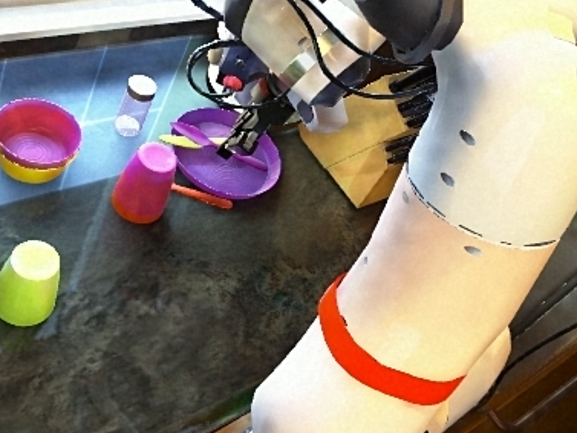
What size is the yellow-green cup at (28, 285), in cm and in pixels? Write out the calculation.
Physical span ≈ 10.2 cm
Endpoints: (11, 324), (47, 245)
Apparent span = sqrt((47 - 11)^2 + (324 - 245)^2) = 87 px
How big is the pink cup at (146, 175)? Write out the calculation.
Physical span ≈ 10.4 cm
Endpoints: (134, 214), (158, 142)
Apparent span = sqrt((158 - 134)^2 + (214 - 142)^2) = 76 px
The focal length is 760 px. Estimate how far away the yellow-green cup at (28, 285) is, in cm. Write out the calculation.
Depth = focal length * physical span / apparent span = 760 * 10.2 / 87 = 89.1 cm
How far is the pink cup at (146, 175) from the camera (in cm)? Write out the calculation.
Depth = focal length * physical span / apparent span = 760 * 10.4 / 76 = 104.0 cm
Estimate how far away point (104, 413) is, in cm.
85.8
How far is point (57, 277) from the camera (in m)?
0.878
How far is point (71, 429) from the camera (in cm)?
83.2
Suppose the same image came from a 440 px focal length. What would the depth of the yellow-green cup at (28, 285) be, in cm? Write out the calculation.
Depth = focal length * physical span / apparent span = 440 * 10.2 / 87 = 51.6 cm
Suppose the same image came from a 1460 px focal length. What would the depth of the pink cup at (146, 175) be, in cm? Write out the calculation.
Depth = focal length * physical span / apparent span = 1460 * 10.4 / 76 = 199.8 cm
